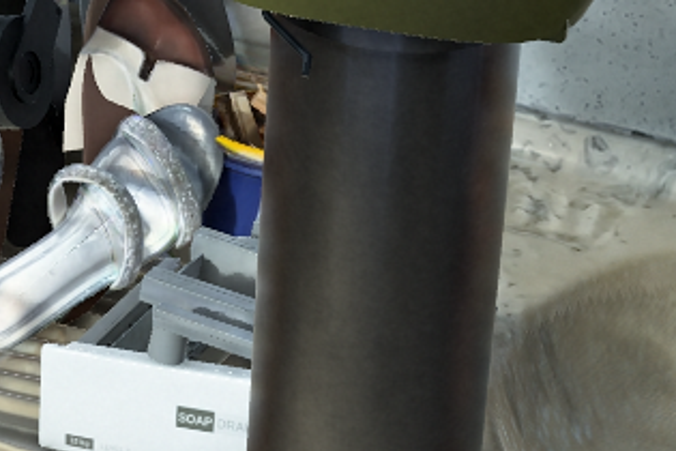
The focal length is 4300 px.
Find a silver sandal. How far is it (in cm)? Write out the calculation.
Location: (157, 179)
Endpoints: (49, 184), (130, 283)
Span in pixels = √((130 − 49)² + (283 − 184)²) = 128 px
Real span ≈ 9.0 cm
Distance from the camera = focal length × real span ÷ span in pixels = 4300 × 9.0 ÷ 128 = 302.3 cm
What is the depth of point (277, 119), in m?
2.337
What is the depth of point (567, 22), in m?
2.232
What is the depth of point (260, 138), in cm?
311.9
